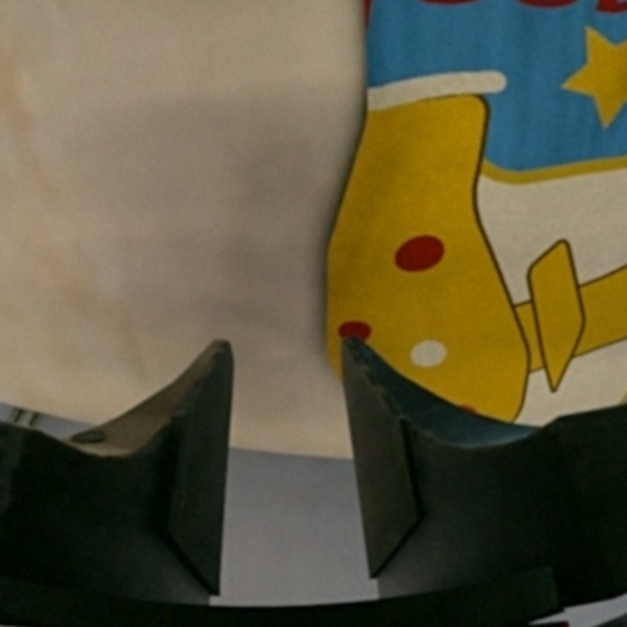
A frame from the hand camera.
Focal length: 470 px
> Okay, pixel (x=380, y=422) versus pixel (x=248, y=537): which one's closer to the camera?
Pixel (x=380, y=422)
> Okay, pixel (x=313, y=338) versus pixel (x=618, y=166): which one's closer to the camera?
Pixel (x=618, y=166)
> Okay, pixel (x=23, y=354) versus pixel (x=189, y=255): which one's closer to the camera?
Pixel (x=189, y=255)
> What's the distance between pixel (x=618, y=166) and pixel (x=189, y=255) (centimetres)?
Approx. 14.8 centimeters
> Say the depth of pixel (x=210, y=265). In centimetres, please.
Approx. 16.6 centimeters
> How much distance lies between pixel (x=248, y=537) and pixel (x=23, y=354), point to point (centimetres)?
Approx. 18.8 centimeters
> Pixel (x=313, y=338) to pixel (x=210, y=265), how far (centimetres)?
Approx. 5.1 centimeters
